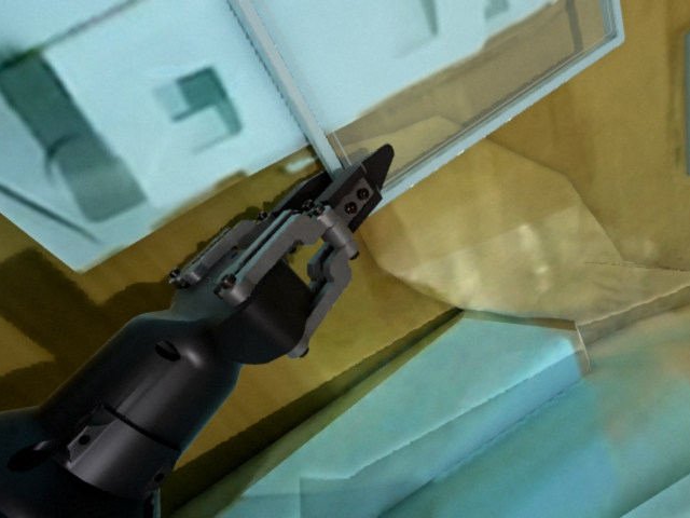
Depth estimate for the point at [596, 451], please.
1) 368 millimetres
2) 211 millimetres
2)
Which is the closer of the two, the translucent plastic sheet located at [456, 217] or the point at [170, 424]?
1) the translucent plastic sheet located at [456, 217]
2) the point at [170, 424]
2)
From where this photo was taken, how far away is the point at [345, 423]?
1) 150 millimetres
2) 252 millimetres
3) 90 millimetres
4) 54 millimetres
2)
Estimate the real-world distance between the translucent plastic sheet located at [456, 217] and the point at [485, 255].
1) 26 millimetres
2) 13 millimetres
3) 50 millimetres
3)
